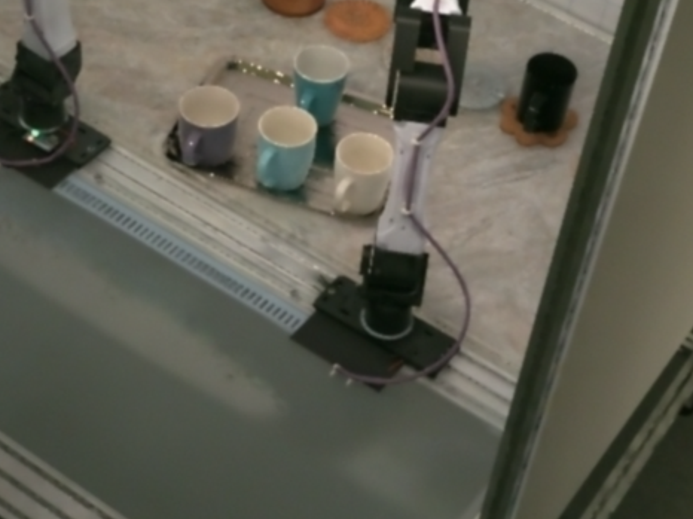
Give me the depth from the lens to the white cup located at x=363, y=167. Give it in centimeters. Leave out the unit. 227
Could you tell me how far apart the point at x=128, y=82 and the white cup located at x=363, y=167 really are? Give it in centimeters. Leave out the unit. 41
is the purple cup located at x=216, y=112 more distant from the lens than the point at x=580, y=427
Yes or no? yes
